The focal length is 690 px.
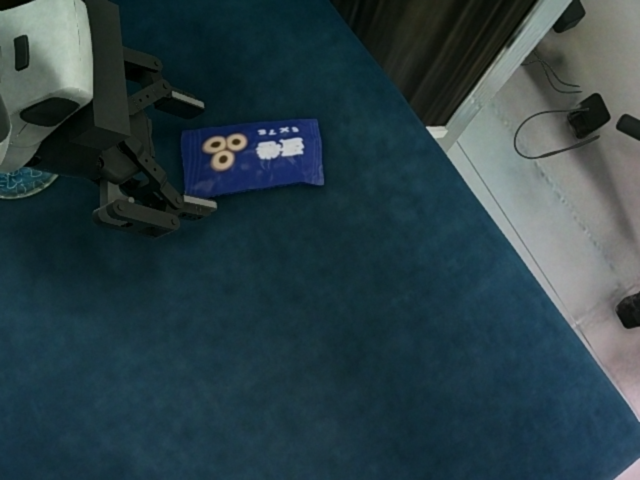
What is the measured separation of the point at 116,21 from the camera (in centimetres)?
43.0

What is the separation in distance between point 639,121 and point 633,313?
0.401 meters

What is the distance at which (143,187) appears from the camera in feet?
1.679

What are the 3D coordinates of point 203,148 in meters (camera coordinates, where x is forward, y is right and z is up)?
(0.600, -0.101, 0.079)

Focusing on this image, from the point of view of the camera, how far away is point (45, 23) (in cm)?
38.8

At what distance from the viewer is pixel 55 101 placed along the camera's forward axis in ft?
1.259

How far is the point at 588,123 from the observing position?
1458mm

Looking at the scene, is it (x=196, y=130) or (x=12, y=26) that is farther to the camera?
(x=196, y=130)

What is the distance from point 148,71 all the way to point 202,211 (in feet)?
0.387

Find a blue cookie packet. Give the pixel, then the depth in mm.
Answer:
[276,156], 602 mm

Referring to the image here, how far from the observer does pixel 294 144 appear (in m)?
0.606

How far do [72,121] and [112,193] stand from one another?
0.280 ft

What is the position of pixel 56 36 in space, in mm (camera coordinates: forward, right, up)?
(383, -146, 113)

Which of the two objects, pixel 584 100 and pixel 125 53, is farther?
pixel 584 100

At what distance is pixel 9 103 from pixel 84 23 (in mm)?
62

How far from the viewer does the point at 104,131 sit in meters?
0.401

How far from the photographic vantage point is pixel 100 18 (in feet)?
1.376

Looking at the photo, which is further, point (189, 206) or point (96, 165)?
point (189, 206)
